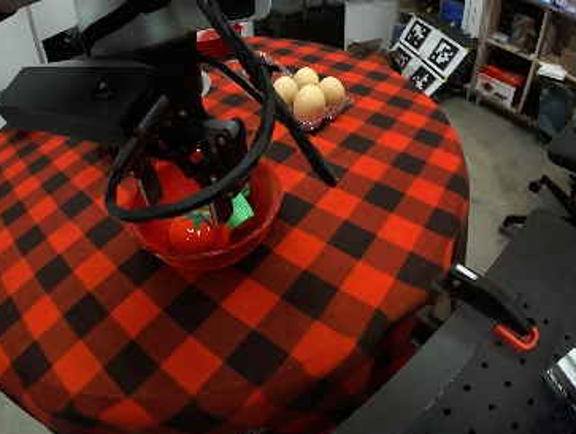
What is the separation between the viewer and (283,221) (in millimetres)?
403

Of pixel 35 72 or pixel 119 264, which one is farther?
pixel 119 264

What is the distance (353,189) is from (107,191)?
0.344m

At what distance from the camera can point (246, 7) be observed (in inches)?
8.10

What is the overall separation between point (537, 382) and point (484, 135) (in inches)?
77.17

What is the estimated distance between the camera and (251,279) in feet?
1.151

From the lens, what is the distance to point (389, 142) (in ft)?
1.665

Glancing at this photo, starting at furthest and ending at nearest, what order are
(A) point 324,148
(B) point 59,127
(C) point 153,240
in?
(A) point 324,148 > (C) point 153,240 > (B) point 59,127

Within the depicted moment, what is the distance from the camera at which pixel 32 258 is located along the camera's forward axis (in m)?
0.368

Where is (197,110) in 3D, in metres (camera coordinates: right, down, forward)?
(-0.066, -0.075, 0.249)

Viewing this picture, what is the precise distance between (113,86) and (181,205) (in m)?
0.082

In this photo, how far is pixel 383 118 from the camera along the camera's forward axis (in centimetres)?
55.6

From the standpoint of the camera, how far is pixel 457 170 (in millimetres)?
457

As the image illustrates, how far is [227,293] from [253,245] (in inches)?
2.09

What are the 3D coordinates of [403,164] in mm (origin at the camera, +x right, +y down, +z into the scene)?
(155, -69, 469)

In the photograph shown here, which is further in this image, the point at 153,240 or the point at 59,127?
the point at 153,240

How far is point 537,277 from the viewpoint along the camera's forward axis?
0.307m
